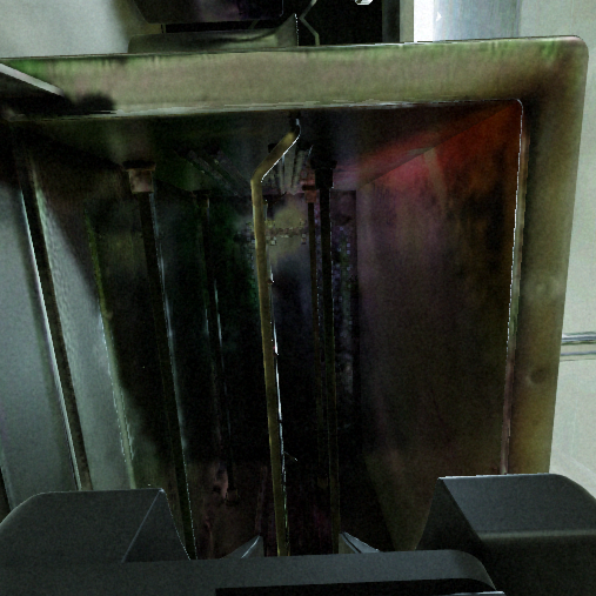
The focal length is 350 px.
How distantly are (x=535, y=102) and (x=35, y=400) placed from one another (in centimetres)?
18.7

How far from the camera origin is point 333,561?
0.04 m

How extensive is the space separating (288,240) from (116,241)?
0.23m

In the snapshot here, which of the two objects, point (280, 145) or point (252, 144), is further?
point (252, 144)

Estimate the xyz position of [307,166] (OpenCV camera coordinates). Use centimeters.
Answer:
(0.6, -8.1, 21.5)

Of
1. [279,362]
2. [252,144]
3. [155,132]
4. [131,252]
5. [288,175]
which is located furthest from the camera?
[279,362]

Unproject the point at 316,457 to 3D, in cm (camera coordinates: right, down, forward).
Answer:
(2.3, 20.0, 43.7)

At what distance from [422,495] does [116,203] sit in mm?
252

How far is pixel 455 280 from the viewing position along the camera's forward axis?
0.17m

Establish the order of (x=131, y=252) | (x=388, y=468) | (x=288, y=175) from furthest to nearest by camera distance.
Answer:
(x=388, y=468) > (x=288, y=175) > (x=131, y=252)

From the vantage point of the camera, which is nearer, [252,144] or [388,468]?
[252,144]

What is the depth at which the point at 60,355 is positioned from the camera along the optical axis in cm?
12.7

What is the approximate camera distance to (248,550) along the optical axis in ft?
0.36

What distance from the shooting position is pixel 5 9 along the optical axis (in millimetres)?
204

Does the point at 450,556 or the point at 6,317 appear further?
the point at 6,317

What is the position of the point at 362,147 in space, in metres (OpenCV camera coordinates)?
(0.032, -0.074, 0.171)

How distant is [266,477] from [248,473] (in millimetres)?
24

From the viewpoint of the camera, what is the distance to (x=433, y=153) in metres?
0.18

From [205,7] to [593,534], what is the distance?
0.53 meters

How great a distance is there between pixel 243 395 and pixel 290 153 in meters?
0.32

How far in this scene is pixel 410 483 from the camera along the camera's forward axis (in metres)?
0.25

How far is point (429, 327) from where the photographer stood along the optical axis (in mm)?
200

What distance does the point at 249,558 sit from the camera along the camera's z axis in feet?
0.12
